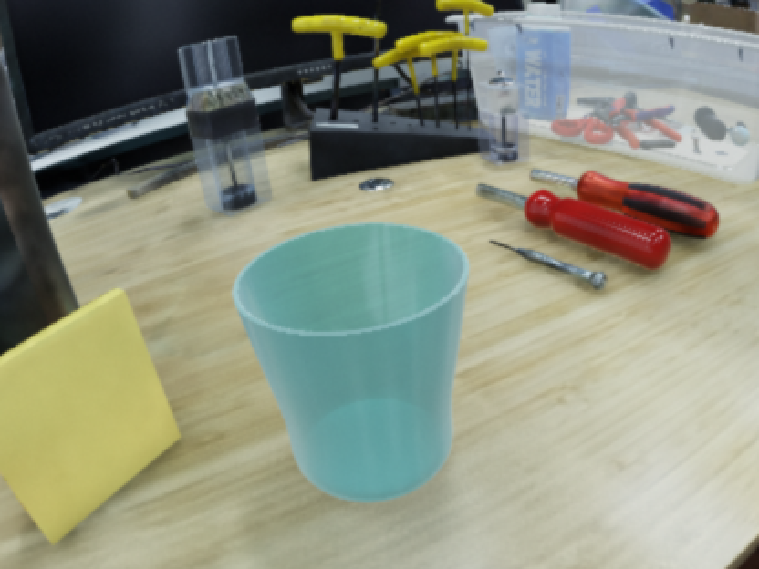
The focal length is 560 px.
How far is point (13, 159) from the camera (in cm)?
24.7
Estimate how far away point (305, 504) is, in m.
0.205
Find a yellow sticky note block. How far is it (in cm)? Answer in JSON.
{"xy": [92, 387], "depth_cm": 19.5}
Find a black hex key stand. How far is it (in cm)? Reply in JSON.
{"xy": [411, 141], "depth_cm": 52.8}
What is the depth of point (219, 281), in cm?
36.3
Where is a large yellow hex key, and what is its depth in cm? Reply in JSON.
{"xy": [298, 24], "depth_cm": 50.0}
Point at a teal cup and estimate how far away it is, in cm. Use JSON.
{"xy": [345, 378], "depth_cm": 15.7}
